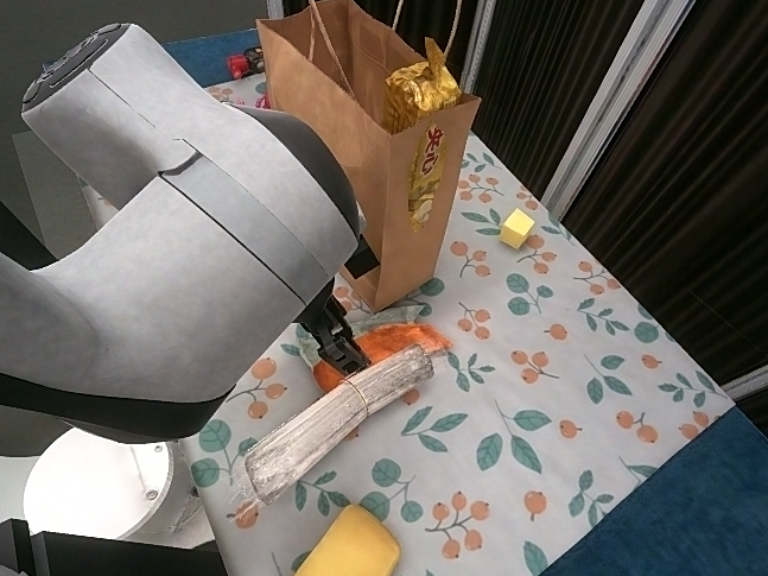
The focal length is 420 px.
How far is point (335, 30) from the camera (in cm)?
46.1
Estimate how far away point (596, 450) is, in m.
0.491
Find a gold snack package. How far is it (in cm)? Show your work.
Location: (437, 88)
Edges: (383, 97), (446, 68)
Size in pixels = √((446 − 383)² + (97 − 68)²) = 69 px
Actual size ≈ 5.9 cm
Depth = focal length × actual size / size in pixels = 420 × 5.9 / 69 = 35.9 cm
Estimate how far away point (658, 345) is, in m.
0.572
